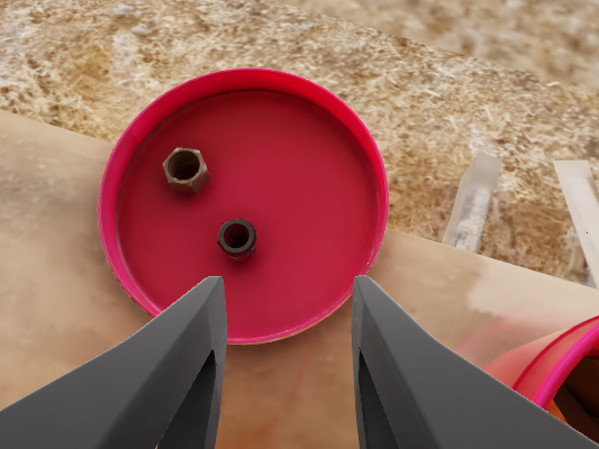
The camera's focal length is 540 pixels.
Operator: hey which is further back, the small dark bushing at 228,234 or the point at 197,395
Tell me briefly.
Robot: I think the small dark bushing at 228,234.
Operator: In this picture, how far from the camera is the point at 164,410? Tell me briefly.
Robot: Close to 6.7 cm.
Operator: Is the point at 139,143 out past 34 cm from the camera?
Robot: No.
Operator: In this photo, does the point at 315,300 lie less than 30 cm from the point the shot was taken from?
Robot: Yes.
